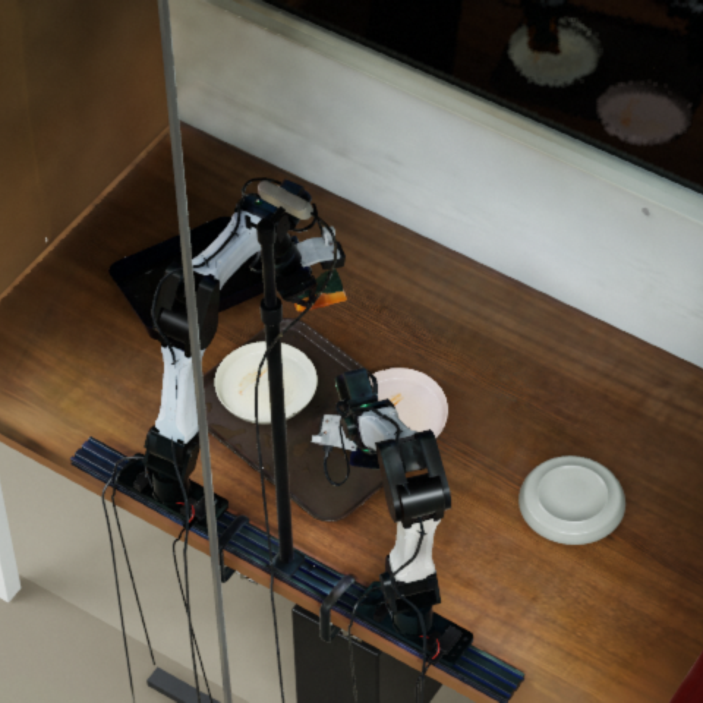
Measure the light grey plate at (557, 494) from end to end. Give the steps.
Physical span ≈ 18.3 cm
Edges: (518, 500), (625, 500)
Span in pixels = 625 - 518 = 107 px
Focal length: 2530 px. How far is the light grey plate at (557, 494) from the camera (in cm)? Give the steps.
Distance from the camera = focal length * physical span / span in pixels = 2530 * 18.3 / 107 = 432.7 cm
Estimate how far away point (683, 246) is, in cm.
437.2
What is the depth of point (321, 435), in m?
4.304
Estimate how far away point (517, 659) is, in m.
4.186
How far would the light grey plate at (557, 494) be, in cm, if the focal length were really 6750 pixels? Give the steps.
Distance from the camera = focal length * physical span / span in pixels = 6750 * 18.3 / 107 = 1154.4 cm
